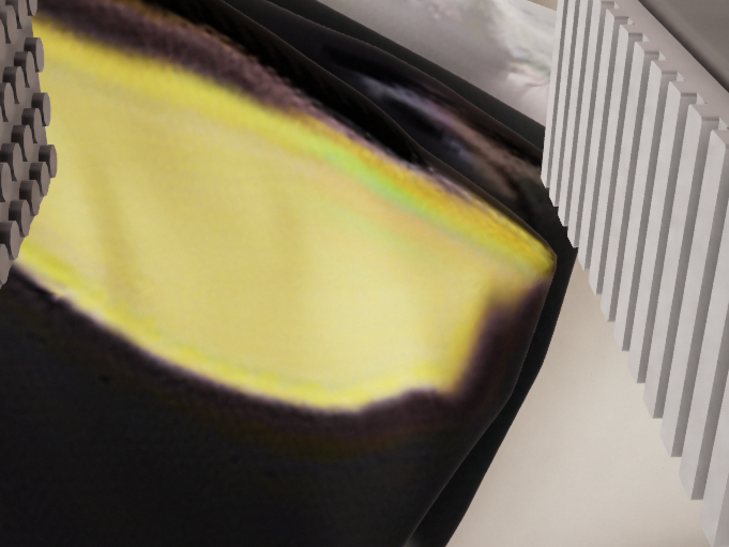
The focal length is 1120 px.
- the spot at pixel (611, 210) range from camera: 8.6 cm
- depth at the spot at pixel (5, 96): 8.8 cm
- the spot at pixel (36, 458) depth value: 21.9 cm
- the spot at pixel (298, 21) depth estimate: 23.8 cm
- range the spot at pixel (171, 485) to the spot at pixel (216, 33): 9.0 cm
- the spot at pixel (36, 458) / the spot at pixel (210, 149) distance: 6.9 cm
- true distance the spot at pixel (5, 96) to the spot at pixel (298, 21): 15.5 cm
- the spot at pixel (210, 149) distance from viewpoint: 21.6 cm
